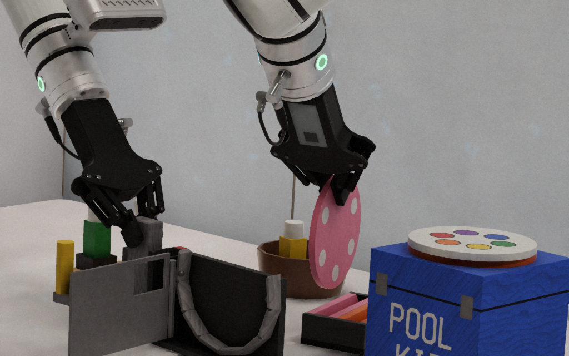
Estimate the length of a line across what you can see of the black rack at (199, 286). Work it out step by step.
Physical size ≈ 18.7 cm
Endpoints: (55, 286), (286, 286)
Size in the image = 286 - 55 = 231 px
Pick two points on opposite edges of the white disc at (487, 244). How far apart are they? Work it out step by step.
Physical size ≈ 10.3 cm
Endpoints: (407, 239), (537, 248)
Size in the image = √((537 - 407)² + (248 - 239)²) = 130 px
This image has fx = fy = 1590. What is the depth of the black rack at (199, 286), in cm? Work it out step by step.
Depth = focal length × physical size / size in the image = 1590 × 18.7 / 231 = 128.7 cm
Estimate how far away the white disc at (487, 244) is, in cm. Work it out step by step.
Depth = focal length × physical size / size in the image = 1590 × 10.3 / 130 = 126.0 cm
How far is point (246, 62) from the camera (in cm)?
179.2
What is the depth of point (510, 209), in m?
1.577
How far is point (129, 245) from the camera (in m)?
1.414
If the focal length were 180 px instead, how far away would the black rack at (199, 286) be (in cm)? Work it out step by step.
Depth = focal length × physical size / size in the image = 180 × 18.7 / 231 = 14.6 cm
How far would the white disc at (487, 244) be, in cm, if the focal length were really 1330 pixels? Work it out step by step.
Depth = focal length × physical size / size in the image = 1330 × 10.3 / 130 = 105.4 cm
